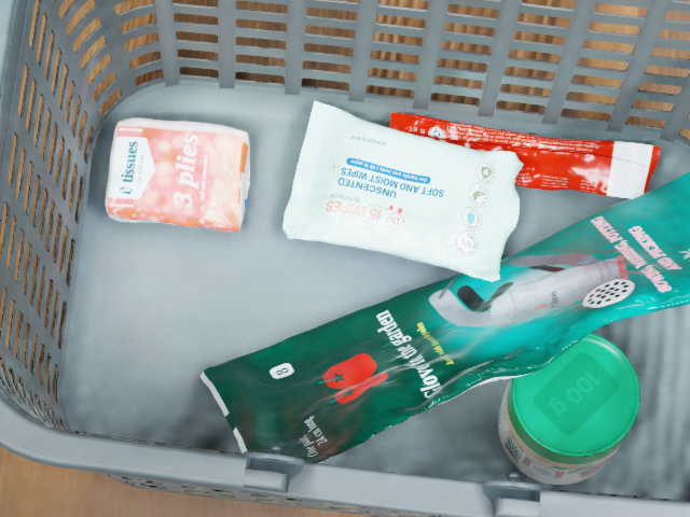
**Question:** From the camera, how far is the spot at (349, 207), in feet? Round it. Digits only.
**Answer:** 5

**Question:** distance the spot at (16, 393) and the spot at (501, 61)
Give it in feet. Round it. Digits only.
**Answer:** 1

**Question:** Compare the spot at (25, 71) with the spot at (16, 393): which one is closer to the camera?
**Answer:** spot at (16, 393)

**Question:** distance camera the wet wipes packet at pixel (352, 181)
Give it in feet. Round it. Digits only.
**Answer:** 5

**Question:** what depth is the pink tissue pack at pixel (176, 165) at
Give it in feet. Round it. Digits only.
**Answer:** 5

**Question:** Quick one: depth of the spot at (238, 178), in feet? Round it. Digits only.
**Answer:** 5

**Question:** I want to know how far the spot at (544, 460) is from the camera. Give it in feet. Round it. Digits only.
**Answer:** 5

**Question:** Depth estimate for the spot at (519, 352), please. Give it in feet. Round it. Digits only.
**Answer:** 5

